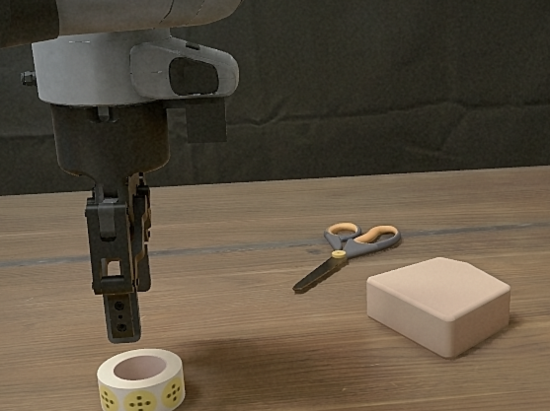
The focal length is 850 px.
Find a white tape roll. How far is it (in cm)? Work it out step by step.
Position in the image: (149, 397)
Edges: (99, 390), (183, 378)
Apparent span = sqrt((183 - 99)**2 + (390 - 378)**2) = 85 px
Actual span ~ 6.2 cm
Distance = focal length * actual span / apparent span = 850 * 6.2 / 85 = 62.0 cm
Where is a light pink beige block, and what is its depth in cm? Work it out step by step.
Position in the image: (443, 294)
Edges: (385, 272), (496, 333)
Apparent span = sqrt((496 - 385)**2 + (333 - 272)**2) = 127 px
Actual span ~ 11.6 cm
Distance = focal length * actual span / apparent span = 850 * 11.6 / 127 = 77.6 cm
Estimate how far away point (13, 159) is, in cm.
124.4
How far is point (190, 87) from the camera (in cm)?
54.9
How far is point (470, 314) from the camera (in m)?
0.716
